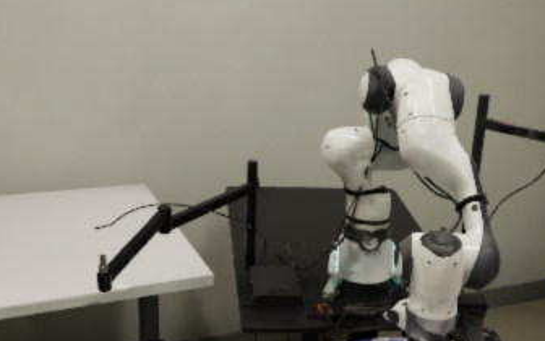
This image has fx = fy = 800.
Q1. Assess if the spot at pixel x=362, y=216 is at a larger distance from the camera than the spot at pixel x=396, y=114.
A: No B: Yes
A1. B

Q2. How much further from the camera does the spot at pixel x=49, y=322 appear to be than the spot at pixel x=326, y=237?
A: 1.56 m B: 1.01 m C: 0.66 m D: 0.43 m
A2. D

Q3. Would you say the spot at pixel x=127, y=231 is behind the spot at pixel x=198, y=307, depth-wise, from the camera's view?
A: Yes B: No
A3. B

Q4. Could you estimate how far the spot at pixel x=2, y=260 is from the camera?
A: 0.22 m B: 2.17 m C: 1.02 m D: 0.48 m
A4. B

